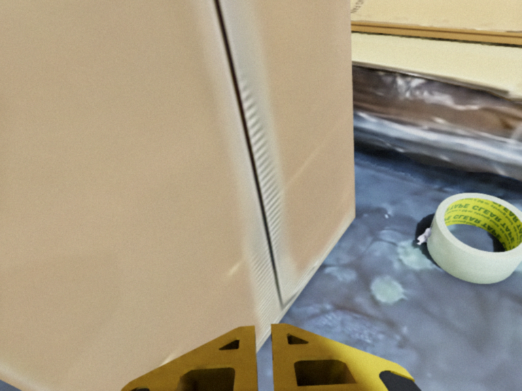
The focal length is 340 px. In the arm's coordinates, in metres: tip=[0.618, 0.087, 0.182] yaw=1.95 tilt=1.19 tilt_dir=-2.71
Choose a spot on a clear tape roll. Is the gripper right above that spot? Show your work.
Clear tape roll: at (436, 239)
Going straight down, the gripper lands: below the picture
Offset right in the picture ~ 0.174 m
Offset up in the picture ~ 0.187 m
Picture right, in the arm's axes = (cos(yaw), sin(yaw)) = (cos(1.95), sin(1.95)) = (-0.370, 0.929)
Picture up, in the arm's axes = (-sin(yaw), cos(yaw)) = (-0.929, -0.370)
Move = offset right * picture right + offset up * picture up = 0.174 * (-0.370, 0.929) + 0.187 * (-0.929, -0.370) = (-0.238, 0.092) m
Target = tip + move = (0.618, 0.087) + (-0.238, 0.092) = (0.380, 0.179) m
Distance to move = sqrt((-0.238)**2 + 0.092**2) = 0.255 m
Lined up (within 0.02 m)? 0.255 >= 0.02, so no
